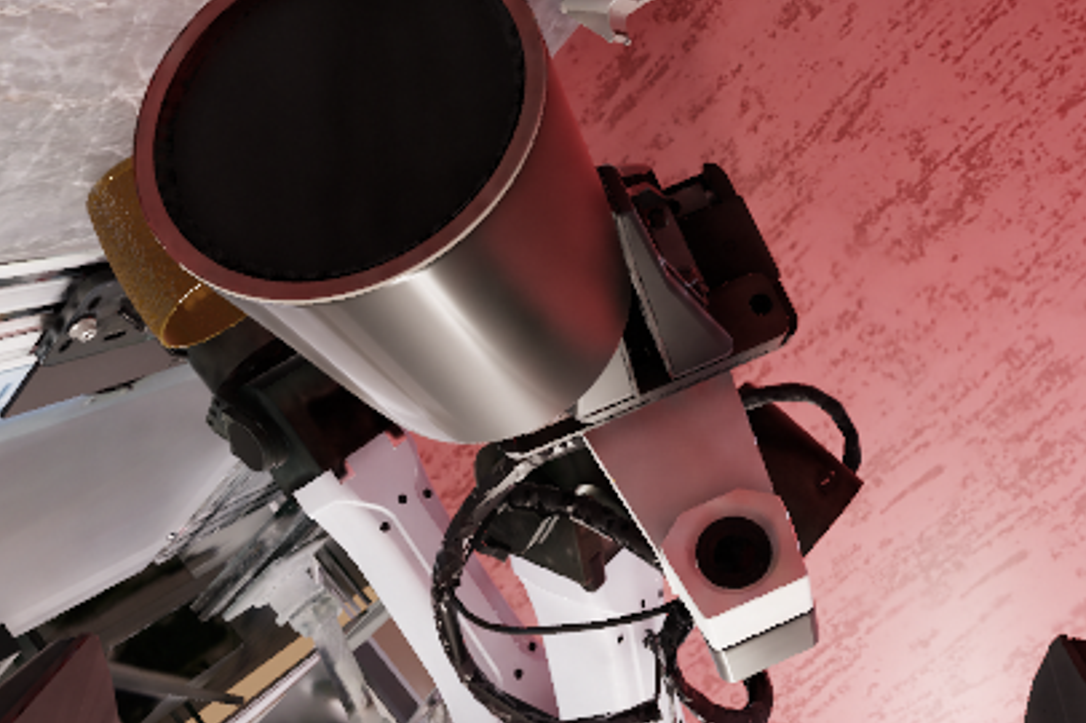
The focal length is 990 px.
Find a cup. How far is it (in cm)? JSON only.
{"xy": [469, 231], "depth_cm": 16.4}
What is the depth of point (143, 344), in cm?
63.1
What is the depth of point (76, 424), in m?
0.662
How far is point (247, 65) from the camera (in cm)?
19.1
